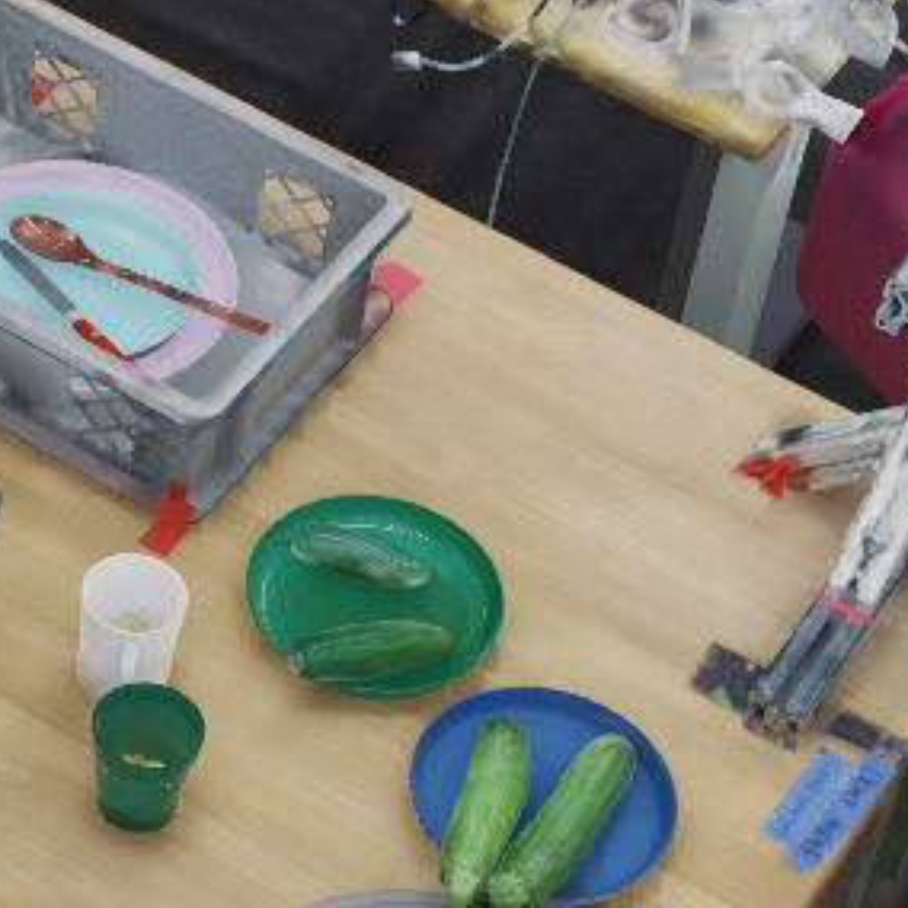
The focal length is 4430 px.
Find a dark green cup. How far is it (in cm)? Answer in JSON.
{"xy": [126, 797], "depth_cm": 294.3}
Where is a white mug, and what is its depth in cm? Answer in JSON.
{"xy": [107, 596], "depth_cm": 306.7}
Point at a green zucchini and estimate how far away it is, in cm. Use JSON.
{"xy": [474, 858], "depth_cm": 291.1}
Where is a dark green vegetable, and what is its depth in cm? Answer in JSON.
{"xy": [391, 650], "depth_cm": 306.9}
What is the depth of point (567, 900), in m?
2.95
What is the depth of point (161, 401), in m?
3.11
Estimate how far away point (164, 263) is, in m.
3.37
